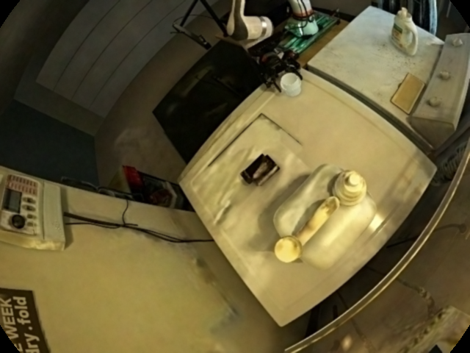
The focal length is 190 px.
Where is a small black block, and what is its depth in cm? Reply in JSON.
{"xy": [258, 175], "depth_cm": 56.2}
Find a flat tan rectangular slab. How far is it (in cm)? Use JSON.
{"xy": [405, 92], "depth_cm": 48.8}
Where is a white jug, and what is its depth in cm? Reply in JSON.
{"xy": [327, 223], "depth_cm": 31.1}
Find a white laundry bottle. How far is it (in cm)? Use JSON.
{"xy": [403, 39], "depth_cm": 45.4}
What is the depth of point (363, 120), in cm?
48.7
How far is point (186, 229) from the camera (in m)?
0.758
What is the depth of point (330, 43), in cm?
68.8
